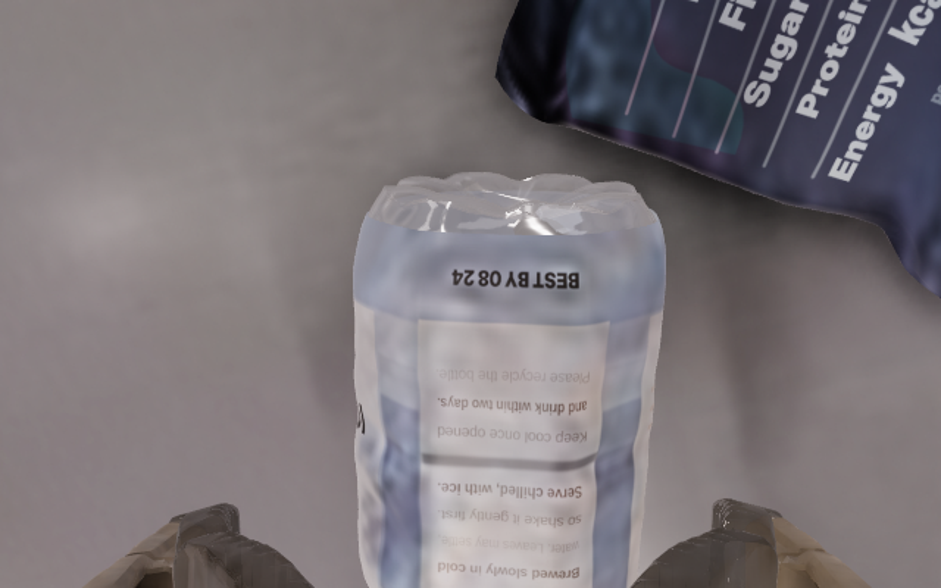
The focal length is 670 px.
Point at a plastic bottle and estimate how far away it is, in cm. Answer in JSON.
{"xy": [499, 403], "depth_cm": 12.0}
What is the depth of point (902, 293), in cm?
16.2
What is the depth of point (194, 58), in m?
0.18
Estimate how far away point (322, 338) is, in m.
0.20
